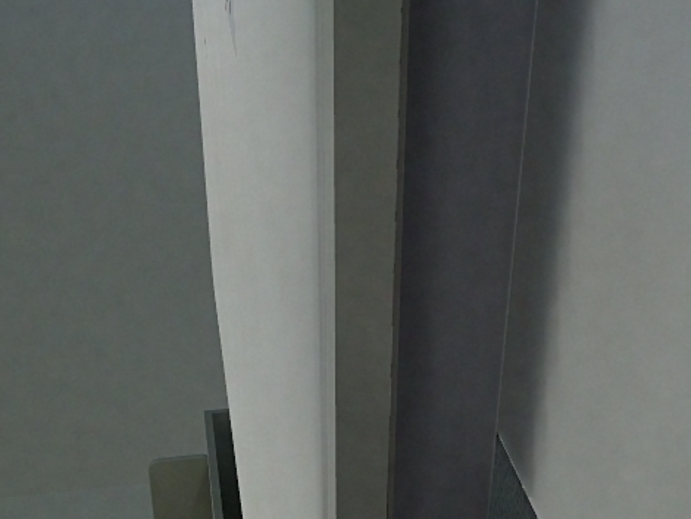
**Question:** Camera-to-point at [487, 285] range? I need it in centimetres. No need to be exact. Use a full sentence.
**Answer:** The camera sees the point at [487, 285] at a depth of 8 cm.

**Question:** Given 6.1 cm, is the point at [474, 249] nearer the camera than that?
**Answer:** no

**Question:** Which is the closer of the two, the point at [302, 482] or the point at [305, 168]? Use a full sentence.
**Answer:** The nearer to the camera, of the point at [302, 482] and the point at [305, 168], is the point at [305, 168].

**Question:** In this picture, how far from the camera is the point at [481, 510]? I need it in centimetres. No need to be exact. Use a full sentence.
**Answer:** Looking through the camera, the point at [481, 510] is about 9 cm away.

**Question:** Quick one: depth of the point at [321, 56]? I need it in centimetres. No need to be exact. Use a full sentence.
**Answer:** The depth at the point at [321, 56] is 7 cm.

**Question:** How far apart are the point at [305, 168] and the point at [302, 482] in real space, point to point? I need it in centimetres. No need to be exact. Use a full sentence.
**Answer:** Measured point to point, the point at [305, 168] and the point at [302, 482] are 3 cm apart.

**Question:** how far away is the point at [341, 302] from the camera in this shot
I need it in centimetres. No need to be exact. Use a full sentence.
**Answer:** The depth of the point at [341, 302] is 8 cm.

